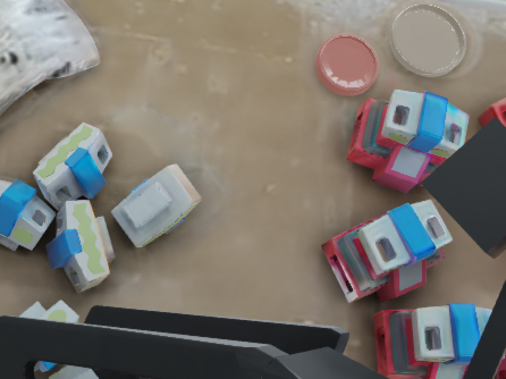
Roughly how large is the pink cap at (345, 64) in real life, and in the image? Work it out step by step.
True size ≈ 3.2 cm
Edge pixels: (323, 42), (369, 87)
Apparent size = √((369 - 323)² + (87 - 42)²) = 64 px
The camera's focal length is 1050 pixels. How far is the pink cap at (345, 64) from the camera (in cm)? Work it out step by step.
Distance = focal length × true size / apparent size = 1050 × 3.2 / 64 = 52.5 cm
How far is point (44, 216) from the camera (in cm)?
47.2
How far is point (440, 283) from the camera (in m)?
0.502
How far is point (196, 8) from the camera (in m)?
0.541
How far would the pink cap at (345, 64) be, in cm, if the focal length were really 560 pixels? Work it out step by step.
Distance = focal length × true size / apparent size = 560 × 3.2 / 64 = 28.0 cm
